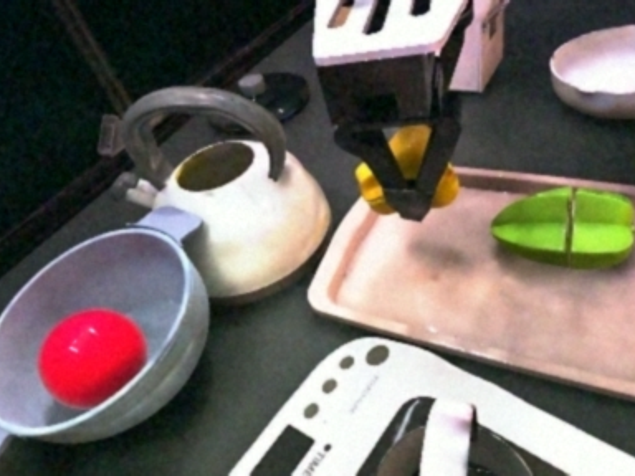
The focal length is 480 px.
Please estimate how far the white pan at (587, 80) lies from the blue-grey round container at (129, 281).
About 404 mm.
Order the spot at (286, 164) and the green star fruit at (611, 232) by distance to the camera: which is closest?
The green star fruit at (611, 232).
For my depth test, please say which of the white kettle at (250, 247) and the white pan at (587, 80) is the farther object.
The white pan.
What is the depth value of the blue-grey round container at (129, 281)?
About 319 mm.
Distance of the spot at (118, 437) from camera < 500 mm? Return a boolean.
True
